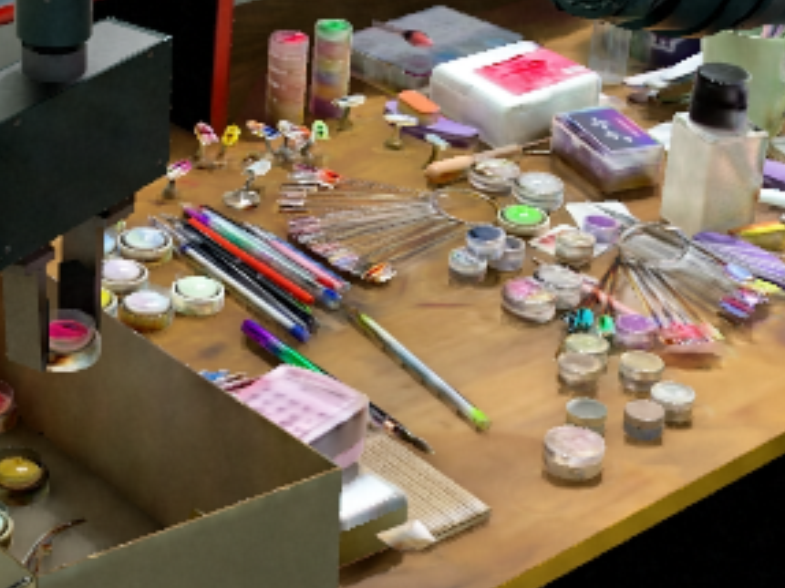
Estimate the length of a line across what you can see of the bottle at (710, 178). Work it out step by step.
Physical size ≈ 7.1 cm
Edge pixels: (664, 172), (760, 185)
Apparent size = √((760 − 664)² + (185 − 172)²) = 97 px
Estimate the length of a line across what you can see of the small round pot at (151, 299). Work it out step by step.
Physical size ≈ 3.5 cm
Edge pixels: (120, 299), (172, 299)
Apparent size = 172 − 120 = 52 px
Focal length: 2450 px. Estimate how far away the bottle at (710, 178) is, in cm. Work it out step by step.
Depth = focal length × physical size / apparent size = 2450 × 7.1 / 97 = 179.3 cm
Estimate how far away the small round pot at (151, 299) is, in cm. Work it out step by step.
Depth = focal length × physical size / apparent size = 2450 × 3.5 / 52 = 164.9 cm
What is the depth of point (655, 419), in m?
1.544
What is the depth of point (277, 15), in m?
2.164
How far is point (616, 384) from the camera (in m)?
1.613
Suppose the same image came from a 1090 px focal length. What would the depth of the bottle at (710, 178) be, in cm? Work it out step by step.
Depth = focal length × physical size / apparent size = 1090 × 7.1 / 97 = 79.8 cm
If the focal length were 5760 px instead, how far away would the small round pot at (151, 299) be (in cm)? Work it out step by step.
Depth = focal length × physical size / apparent size = 5760 × 3.5 / 52 = 387.7 cm
